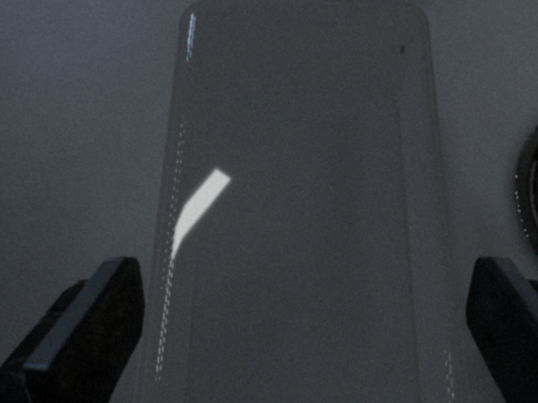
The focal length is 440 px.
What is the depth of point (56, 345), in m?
0.08
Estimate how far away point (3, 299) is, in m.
0.17
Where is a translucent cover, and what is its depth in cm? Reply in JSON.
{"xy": [311, 391], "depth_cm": 9.7}
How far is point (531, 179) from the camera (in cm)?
18.1
